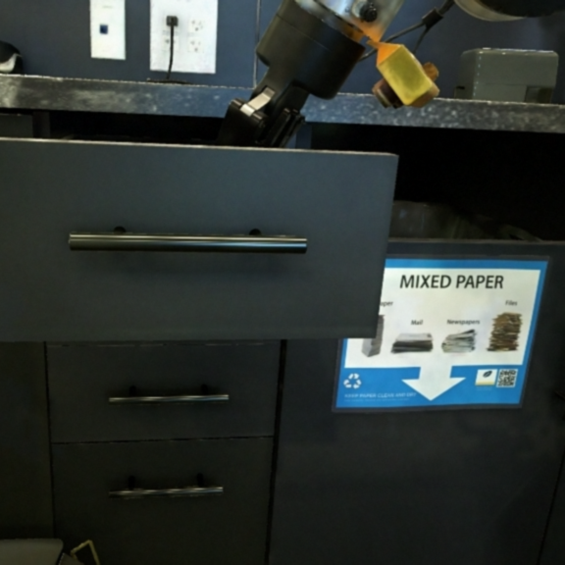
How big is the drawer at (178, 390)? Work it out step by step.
Real size ≈ 30.4 cm
Edge pixels: (49, 394), (277, 387)
Size in the image = √((277 - 49)² + (394 - 387)²) = 228 px
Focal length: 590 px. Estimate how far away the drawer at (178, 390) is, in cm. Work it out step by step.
Distance = focal length × real size / size in the image = 590 × 30.4 / 228 = 78.7 cm
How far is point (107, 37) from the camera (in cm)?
120.5
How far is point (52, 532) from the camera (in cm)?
82.8
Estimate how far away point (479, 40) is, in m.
1.31
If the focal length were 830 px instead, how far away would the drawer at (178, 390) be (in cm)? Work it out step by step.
Distance = focal length × real size / size in the image = 830 × 30.4 / 228 = 110.7 cm
